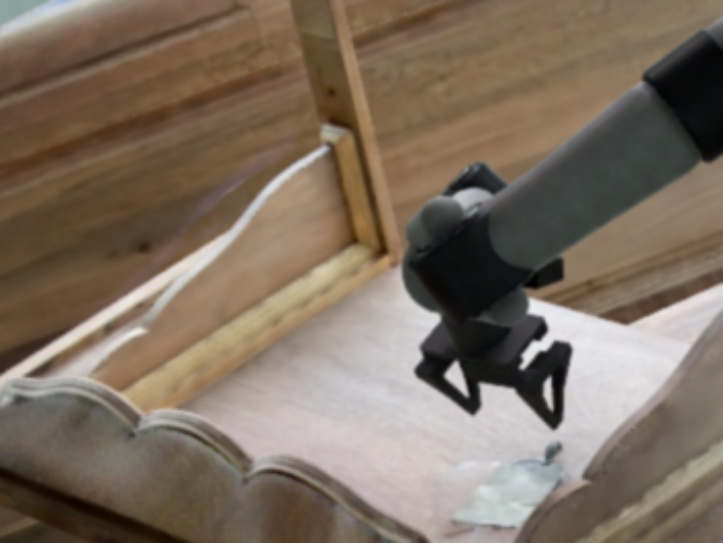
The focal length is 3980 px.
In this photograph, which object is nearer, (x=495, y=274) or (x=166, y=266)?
(x=495, y=274)

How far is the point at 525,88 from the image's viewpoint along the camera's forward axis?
4561mm

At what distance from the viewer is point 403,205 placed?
14.885 feet

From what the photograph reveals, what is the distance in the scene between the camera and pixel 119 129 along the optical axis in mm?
4454

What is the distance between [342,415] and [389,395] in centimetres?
5.2

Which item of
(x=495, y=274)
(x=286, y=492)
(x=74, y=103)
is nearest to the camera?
(x=495, y=274)

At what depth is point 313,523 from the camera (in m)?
3.533

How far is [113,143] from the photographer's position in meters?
4.459

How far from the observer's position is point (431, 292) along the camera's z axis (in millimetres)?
3112

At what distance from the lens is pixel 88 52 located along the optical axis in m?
4.447

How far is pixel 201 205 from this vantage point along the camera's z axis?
448.5cm

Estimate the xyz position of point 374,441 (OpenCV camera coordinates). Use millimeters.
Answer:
(13, 165, 3851)

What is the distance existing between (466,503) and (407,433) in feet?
0.550

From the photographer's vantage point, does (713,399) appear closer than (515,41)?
Yes

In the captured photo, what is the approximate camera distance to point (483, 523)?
3665 millimetres

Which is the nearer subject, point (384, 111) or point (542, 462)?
point (542, 462)

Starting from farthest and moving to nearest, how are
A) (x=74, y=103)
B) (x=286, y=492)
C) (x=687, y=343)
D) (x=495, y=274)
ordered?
(x=74, y=103)
(x=687, y=343)
(x=286, y=492)
(x=495, y=274)

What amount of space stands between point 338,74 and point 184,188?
458 millimetres

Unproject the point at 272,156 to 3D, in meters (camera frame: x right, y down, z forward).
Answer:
(-0.100, -0.130, 4.500)

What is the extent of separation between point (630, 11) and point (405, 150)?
308 mm

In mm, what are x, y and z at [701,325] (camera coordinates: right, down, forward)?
(334, 53, 3922)

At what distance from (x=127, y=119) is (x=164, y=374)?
0.532 m

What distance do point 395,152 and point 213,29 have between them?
25.2 cm
